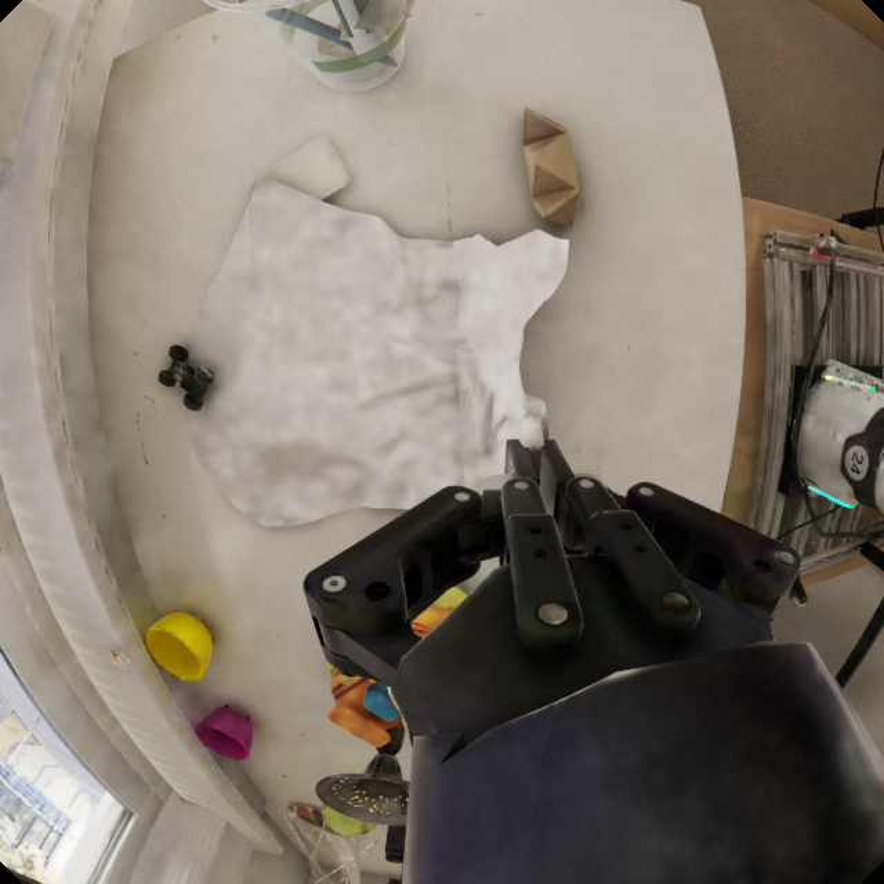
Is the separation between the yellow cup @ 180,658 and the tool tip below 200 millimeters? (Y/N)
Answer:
N
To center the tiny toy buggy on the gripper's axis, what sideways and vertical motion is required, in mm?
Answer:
left by 192 / up by 25
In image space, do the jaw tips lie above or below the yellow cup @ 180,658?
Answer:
above
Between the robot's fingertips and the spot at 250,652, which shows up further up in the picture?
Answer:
the robot's fingertips
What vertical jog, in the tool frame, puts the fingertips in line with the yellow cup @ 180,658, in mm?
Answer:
down by 204
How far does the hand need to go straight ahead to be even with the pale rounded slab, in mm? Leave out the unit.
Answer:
75
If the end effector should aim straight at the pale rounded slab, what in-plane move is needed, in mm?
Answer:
left by 102 / up by 130
